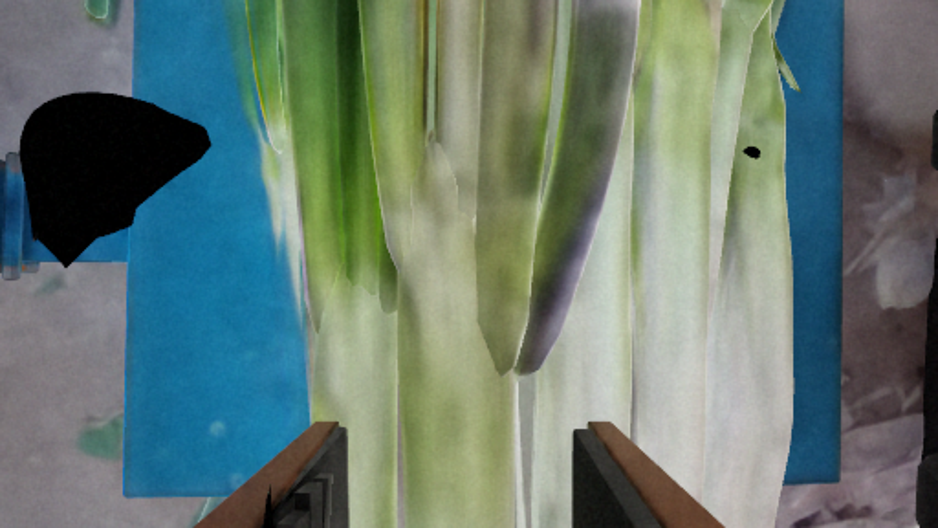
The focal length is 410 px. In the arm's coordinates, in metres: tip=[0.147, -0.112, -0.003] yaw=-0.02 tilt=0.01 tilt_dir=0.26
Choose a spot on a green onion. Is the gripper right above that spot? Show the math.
Green onion: at (261, 13)
Going straight down, the gripper lands at: (463, 438)
Offset right in the image ≈ -0.089 m
Offset up in the image ≈ 0.149 m
Image right, in the arm's axes = (cos(yaw), sin(yaw)) = (cos(-0.02), sin(-0.02)) = (1.000, -0.020)
Image up, in the arm's axes = (-sin(yaw), cos(yaw)) = (0.020, 1.000)
Move = offset right × image right + offset up × image up = -0.089 × (1.000, -0.020) + 0.149 × (0.020, 1.000) = (-0.086, 0.151) m
New position = tip + move = (0.147, -0.112) + (-0.086, 0.151) = (0.061, 0.039) m
Length of the move = √((-0.086)² + 0.151²) = 0.174 m
Lined up (within 0.02 m)? 0.174 ≥ 0.02, so no
